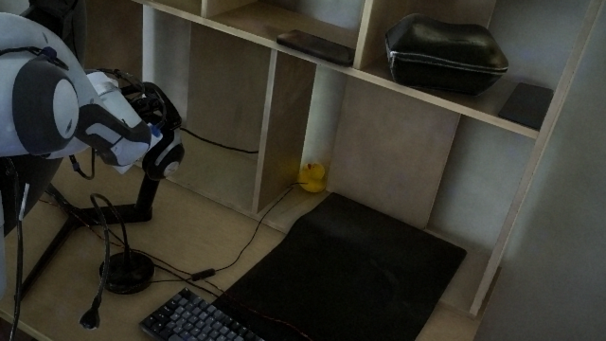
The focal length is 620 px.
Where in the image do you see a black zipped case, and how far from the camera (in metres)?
[472, 73], 1.203 metres

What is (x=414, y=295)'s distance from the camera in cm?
143.4

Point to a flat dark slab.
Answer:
(299, 37)

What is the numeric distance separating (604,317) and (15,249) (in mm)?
1443

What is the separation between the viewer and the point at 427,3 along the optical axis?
1401 millimetres

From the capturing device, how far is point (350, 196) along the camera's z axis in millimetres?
1724

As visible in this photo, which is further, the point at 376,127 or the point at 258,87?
the point at 258,87

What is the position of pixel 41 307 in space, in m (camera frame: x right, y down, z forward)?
(-0.539, 0.282, 1.269)

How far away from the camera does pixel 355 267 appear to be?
149.1cm

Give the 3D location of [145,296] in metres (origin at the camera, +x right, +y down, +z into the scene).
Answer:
(-0.342, 0.272, 1.336)

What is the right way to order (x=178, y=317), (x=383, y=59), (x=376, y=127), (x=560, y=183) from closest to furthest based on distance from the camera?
(x=178, y=317)
(x=383, y=59)
(x=560, y=183)
(x=376, y=127)

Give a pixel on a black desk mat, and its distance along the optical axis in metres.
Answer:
(363, 269), 1.486 metres

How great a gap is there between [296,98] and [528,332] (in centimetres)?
90.2

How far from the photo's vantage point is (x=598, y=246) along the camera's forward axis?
1.499 metres

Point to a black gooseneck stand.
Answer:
(138, 266)

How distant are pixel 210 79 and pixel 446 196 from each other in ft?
2.456

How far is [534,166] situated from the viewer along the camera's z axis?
119.5 cm

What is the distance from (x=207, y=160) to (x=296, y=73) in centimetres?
44.4

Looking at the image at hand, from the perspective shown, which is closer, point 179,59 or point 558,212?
point 558,212

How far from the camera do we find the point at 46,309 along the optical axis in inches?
49.87

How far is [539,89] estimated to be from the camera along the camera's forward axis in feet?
4.428
